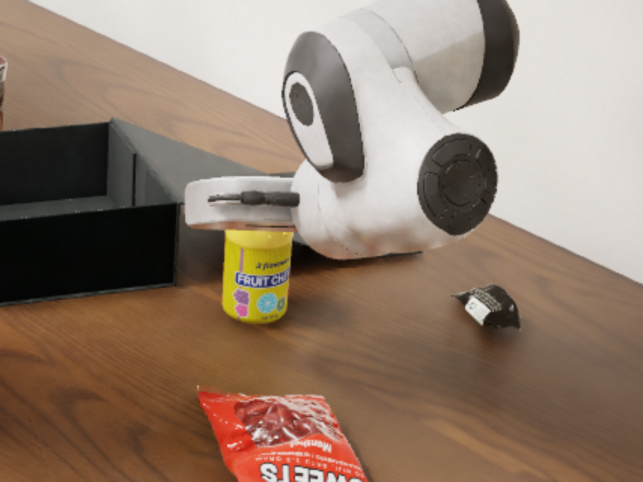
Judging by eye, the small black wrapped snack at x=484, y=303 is 1.76 m from the camera.
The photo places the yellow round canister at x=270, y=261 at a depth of 1.70 m.
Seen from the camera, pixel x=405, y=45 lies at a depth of 1.41 m.
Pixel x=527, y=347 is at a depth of 1.73 m.
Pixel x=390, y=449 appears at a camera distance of 1.56 m.
